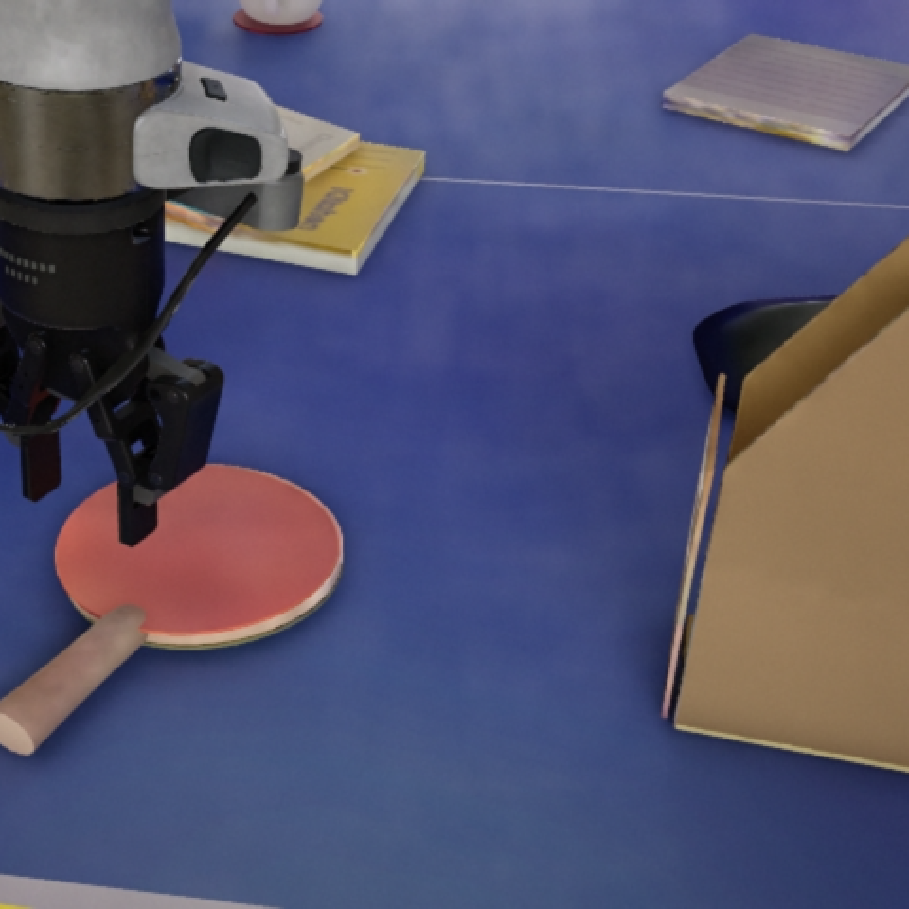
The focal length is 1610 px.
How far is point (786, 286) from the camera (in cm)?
114.5
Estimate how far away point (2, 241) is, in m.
0.674
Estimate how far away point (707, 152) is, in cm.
134.3
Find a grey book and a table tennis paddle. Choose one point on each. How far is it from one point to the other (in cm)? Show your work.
Grey book: pixel (834, 91), depth ≈ 141.5 cm
Table tennis paddle: pixel (288, 546), depth ≈ 86.9 cm
Gap in the image plane ≈ 61.8 cm
Depth gap = 141.5 − 86.9 = 54.6 cm
Straight-line distance = √(gap in the image plane² + depth gap²) = √(61.8² + 54.6²) = 82.5 cm
